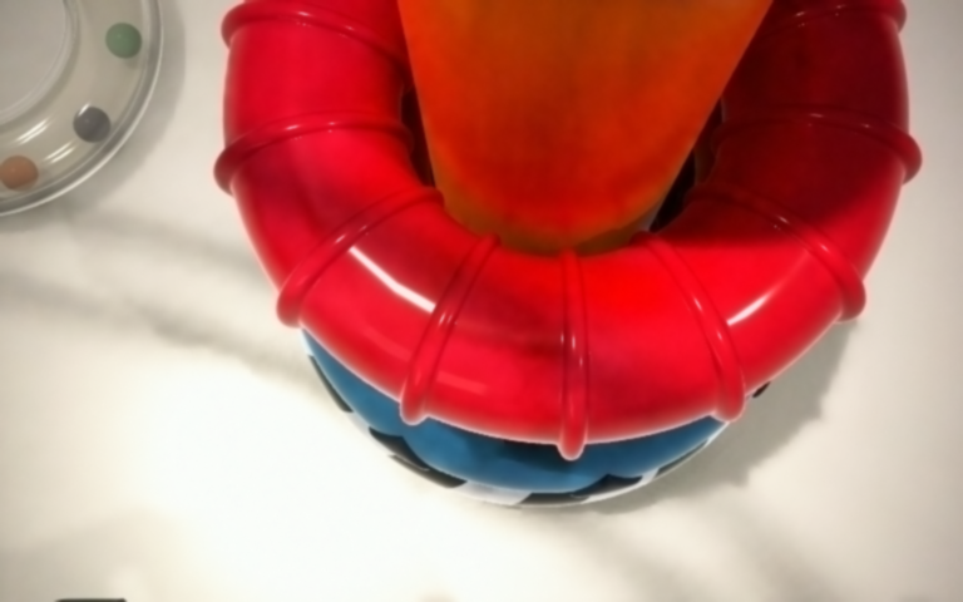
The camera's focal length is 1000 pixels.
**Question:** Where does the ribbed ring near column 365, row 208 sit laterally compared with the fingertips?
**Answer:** 0.024 m left to line up with the ribbed ring near column 365, row 208.

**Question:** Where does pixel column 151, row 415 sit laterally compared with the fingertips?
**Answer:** 0.082 m left to line up with pixel column 151, row 415.

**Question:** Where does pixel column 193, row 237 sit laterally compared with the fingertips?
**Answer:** 0.075 m left to line up with pixel column 193, row 237.

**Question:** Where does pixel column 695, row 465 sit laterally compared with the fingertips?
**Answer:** 0.036 m right to line up with pixel column 695, row 465.

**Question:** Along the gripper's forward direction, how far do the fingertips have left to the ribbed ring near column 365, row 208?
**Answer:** It's 0.034 m.

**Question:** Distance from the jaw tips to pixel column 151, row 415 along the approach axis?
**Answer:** 0.095 m ahead.

